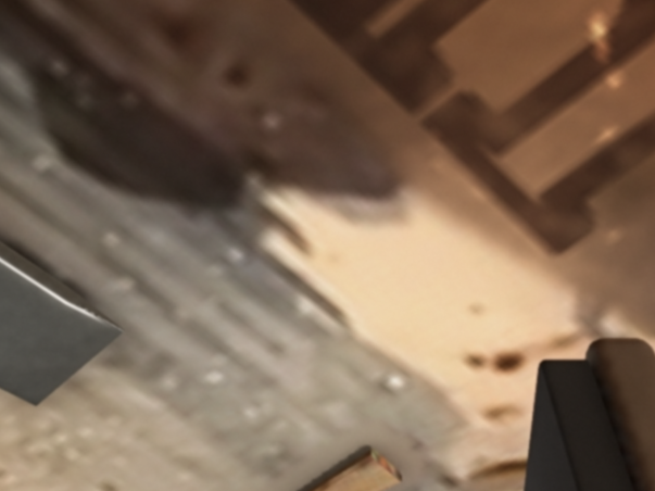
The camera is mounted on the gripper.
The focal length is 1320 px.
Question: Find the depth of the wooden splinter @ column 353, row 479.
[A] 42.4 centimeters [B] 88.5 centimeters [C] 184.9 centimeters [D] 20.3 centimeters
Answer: [D]

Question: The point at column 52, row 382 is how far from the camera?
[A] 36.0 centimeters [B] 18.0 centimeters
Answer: [B]

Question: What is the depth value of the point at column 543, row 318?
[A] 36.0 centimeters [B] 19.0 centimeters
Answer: [B]

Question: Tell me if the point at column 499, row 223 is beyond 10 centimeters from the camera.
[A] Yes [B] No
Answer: [A]

